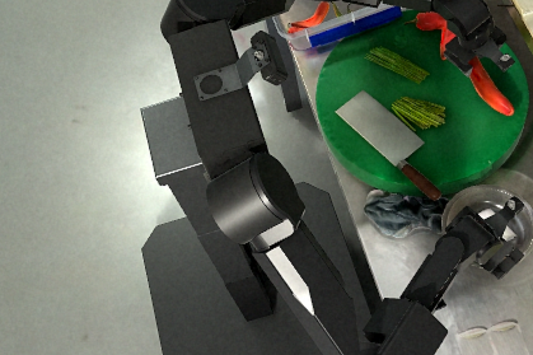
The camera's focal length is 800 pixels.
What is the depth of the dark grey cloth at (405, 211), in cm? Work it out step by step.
Real size ≈ 9.5 cm
Edge pixels: (402, 237), (407, 196)
Apparent size = sqrt((407 - 402)^2 + (237 - 196)^2) = 41 px
Depth = focal length * real size / apparent size = 800 * 9.5 / 41 = 185.4 cm
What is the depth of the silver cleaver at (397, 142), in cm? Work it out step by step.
Real size ≈ 8.7 cm
Edge pixels: (385, 157), (410, 129)
Apparent size = sqrt((410 - 385)^2 + (157 - 129)^2) = 38 px
Depth = focal length * real size / apparent size = 800 * 8.7 / 38 = 183.2 cm
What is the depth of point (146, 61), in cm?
315.1
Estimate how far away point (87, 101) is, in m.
3.13
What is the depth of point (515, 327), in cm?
162.7
